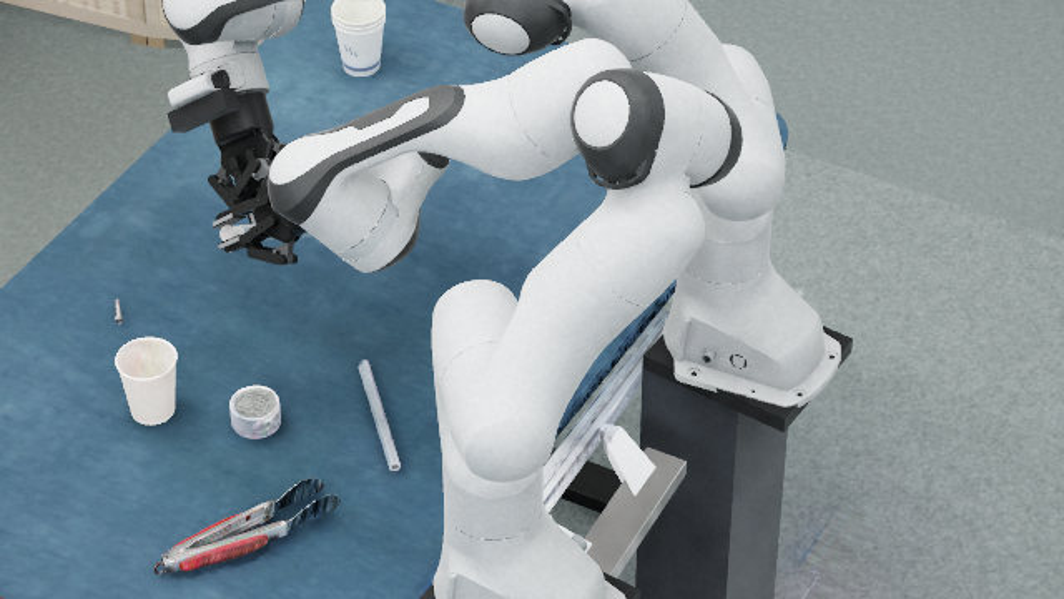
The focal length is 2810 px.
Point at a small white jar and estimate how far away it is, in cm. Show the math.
Position in the image: (246, 411)
Edges: (229, 409), (280, 409)
Size in pixels = 280 - 229 = 51 px
True size: about 6.2 cm
Distance from the camera = focal length * true size / size in pixels = 2810 * 6.2 / 51 = 341.6 cm
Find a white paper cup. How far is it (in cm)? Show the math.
Position in the image: (145, 393)
Edges: (146, 338), (146, 424)
Size in pixels = 424 - 338 = 86 px
True size: about 10.5 cm
Distance from the camera = focal length * true size / size in pixels = 2810 * 10.5 / 86 = 343.1 cm
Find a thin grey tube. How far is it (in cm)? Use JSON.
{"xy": [388, 448], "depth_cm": 338.1}
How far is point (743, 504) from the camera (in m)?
3.624
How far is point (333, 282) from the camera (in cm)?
362.2
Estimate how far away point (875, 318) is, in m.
4.654
